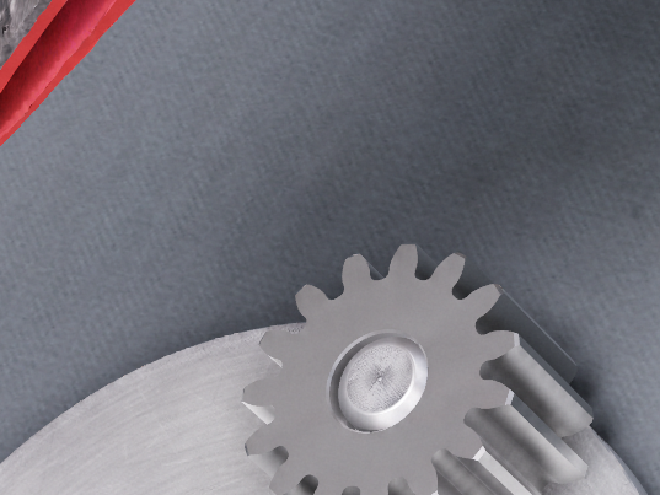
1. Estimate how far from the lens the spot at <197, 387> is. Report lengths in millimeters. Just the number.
745
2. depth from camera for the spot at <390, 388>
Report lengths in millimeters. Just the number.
697
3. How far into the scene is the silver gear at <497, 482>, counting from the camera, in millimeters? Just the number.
693
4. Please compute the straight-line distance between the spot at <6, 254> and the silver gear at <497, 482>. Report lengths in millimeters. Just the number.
121
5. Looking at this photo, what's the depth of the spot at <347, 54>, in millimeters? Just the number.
771
